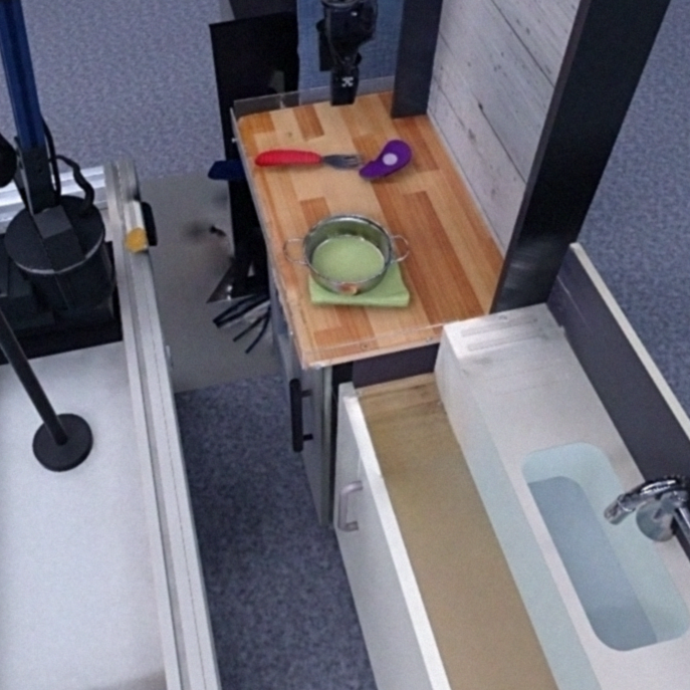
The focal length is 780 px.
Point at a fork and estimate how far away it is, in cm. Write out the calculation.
Position in the image: (277, 159)
Edge pixels: (256, 157), (364, 162)
Size in the image = √((364 - 256)² + (162 - 157)²) = 108 px
True size ≈ 13.1 cm
Distance = focal length · true size / size in the image = 780 · 13.1 / 108 = 94.6 cm
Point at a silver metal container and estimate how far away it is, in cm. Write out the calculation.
Position in the image: (324, 229)
Edge pixels: (315, 223), (382, 279)
Size in the image = √((382 - 315)² + (279 - 223)²) = 87 px
True size ≈ 9.5 cm
Distance = focal length · true size / size in the image = 780 · 9.5 / 87 = 85.2 cm
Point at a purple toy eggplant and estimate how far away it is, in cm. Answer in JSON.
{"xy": [398, 150], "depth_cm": 93.5}
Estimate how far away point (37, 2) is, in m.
2.143
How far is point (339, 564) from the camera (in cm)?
114.2
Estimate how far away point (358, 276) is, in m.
0.827
